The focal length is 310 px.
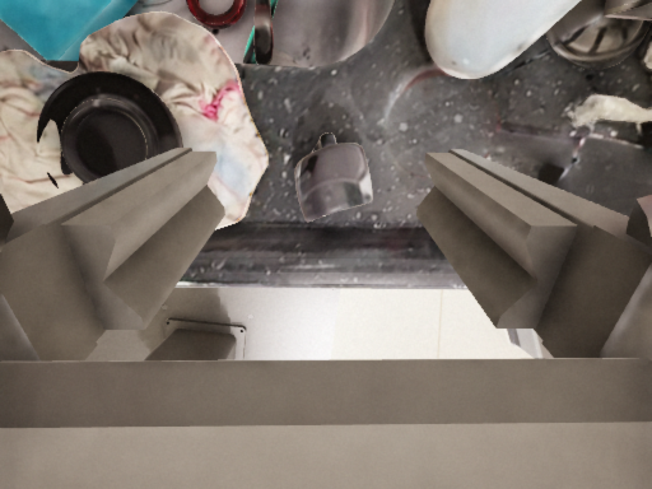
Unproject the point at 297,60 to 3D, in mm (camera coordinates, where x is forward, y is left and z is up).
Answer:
(308, 28, 180)

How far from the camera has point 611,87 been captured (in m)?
0.197

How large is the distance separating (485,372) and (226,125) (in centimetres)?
19.1

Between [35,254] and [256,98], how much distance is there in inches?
6.77

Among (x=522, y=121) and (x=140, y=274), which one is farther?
(x=522, y=121)

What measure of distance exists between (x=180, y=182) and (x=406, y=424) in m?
0.070

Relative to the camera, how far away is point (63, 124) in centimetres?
17.9

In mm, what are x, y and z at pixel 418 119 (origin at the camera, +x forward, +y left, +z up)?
(196, -57, 78)

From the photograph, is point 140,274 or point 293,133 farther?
point 293,133

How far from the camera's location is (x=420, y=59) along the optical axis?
0.190 meters

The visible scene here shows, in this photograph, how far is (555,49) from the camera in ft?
0.623

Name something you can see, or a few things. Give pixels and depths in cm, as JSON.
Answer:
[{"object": "small white rag strip", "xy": [618, 112], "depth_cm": 19.3}, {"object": "red plastic ring", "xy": [201, 15], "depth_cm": 29.7}]

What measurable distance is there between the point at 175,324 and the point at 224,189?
0.598 meters

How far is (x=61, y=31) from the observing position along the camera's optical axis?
27.8 cm

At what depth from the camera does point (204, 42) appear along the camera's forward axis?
0.175 meters

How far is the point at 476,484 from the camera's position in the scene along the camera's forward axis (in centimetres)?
1.6

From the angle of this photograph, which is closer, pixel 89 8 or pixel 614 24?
pixel 614 24

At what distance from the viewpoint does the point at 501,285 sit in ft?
0.198
